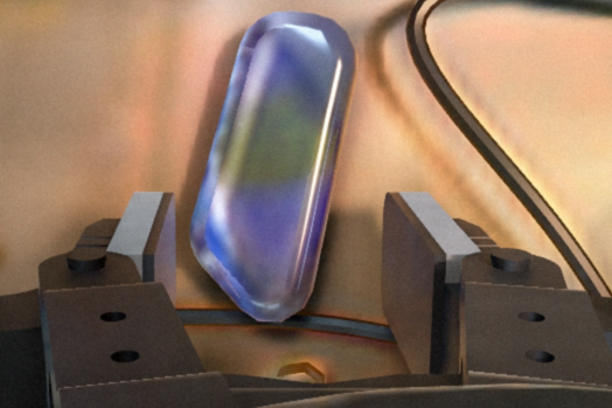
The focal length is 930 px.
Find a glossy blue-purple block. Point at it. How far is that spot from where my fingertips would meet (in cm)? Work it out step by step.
Where the fingertips would meet: pixel (280, 258), depth: about 15.7 cm
Glossy blue-purple block: pixel (275, 131), depth: about 17.1 cm
Ahead = object depth - fingertip depth = 17.1 - 15.7 = 1.4 cm
Right of the fingertips: about 0.0 cm
Down from the fingertips: about -2.2 cm
Straight-line distance = sqrt(ahead^2 + right^2 + down^2) = sqrt(1.4^2 + 0.0^2 + (-2.2)^2) = 2.6 cm
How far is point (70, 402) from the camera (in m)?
0.07
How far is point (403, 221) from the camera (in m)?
0.14
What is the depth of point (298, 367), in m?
0.18
